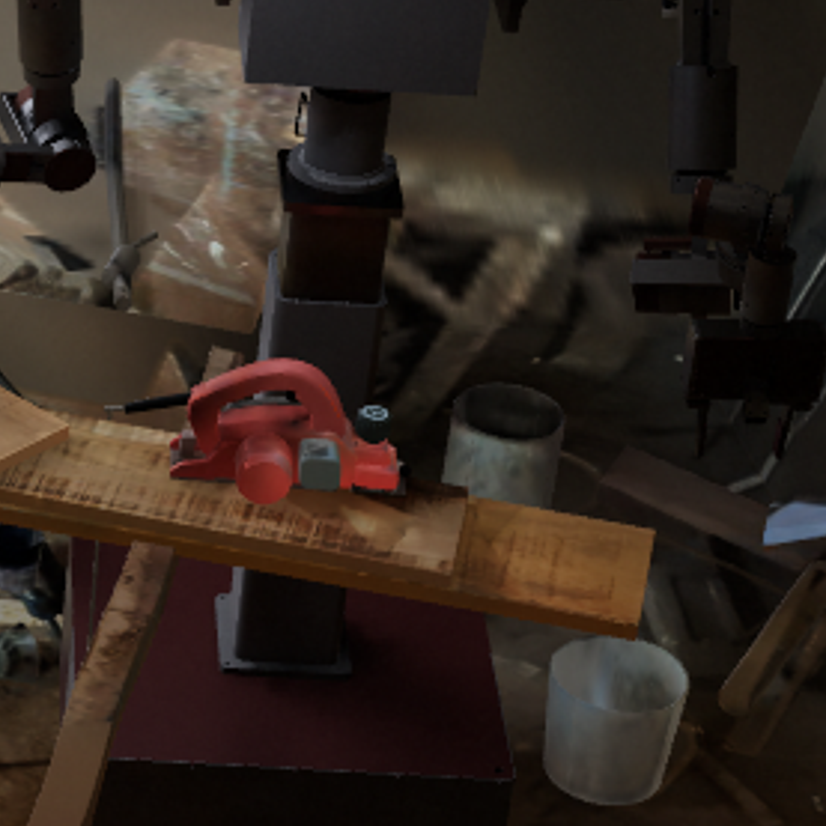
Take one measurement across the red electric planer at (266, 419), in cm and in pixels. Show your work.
True size ≈ 16.2 cm
Edges: (264, 361), (271, 503)
Size in the image = √((271 - 264)² + (503 - 361)²) = 142 px
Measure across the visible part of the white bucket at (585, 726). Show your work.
True size ≈ 18.4 cm
Edges: (546, 715), (676, 725)
Size in the image = √((676 - 546)² + (725 - 715)²) = 130 px
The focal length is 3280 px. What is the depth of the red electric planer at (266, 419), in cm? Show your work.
Depth = focal length × true size / size in the image = 3280 × 16.2 / 142 = 374.2 cm
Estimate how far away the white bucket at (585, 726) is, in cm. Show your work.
Depth = focal length × true size / size in the image = 3280 × 18.4 / 130 = 464.2 cm
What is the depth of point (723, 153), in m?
3.904
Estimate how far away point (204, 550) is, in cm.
372.8
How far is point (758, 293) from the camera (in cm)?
365.4
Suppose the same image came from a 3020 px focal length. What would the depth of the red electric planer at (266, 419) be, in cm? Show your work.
Depth = focal length × true size / size in the image = 3020 × 16.2 / 142 = 344.5 cm
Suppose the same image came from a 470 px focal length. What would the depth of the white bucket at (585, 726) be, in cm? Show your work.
Depth = focal length × true size / size in the image = 470 × 18.4 / 130 = 66.5 cm
